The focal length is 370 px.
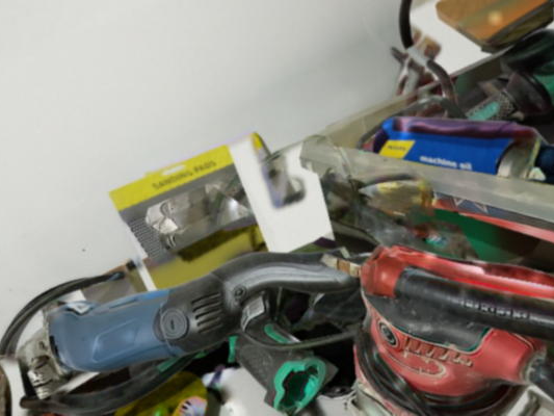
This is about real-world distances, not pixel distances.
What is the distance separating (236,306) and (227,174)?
195mm

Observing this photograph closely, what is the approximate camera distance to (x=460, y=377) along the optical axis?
8.89 inches

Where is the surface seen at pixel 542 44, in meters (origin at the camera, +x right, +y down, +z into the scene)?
(0.264, -0.163, 0.368)

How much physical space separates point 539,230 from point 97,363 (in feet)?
1.126

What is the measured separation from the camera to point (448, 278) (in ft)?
0.802

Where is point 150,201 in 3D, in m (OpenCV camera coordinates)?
(-0.143, -0.008, 0.415)

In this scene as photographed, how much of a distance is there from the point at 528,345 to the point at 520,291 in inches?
1.16

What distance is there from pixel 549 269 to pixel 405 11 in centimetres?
29.3

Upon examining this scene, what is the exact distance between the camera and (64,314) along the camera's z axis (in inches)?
12.76

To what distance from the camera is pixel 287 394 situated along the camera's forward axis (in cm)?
31.7

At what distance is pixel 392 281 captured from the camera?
0.245 metres

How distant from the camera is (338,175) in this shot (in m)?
0.371

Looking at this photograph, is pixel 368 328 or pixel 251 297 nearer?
pixel 368 328

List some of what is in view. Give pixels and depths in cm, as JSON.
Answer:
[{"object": "blue container", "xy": [476, 152], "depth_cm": 30.1}]

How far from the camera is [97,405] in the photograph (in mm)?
310

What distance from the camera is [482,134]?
30.1cm

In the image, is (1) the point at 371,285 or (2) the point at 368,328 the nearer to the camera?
(1) the point at 371,285

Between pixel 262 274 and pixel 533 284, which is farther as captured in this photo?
pixel 262 274
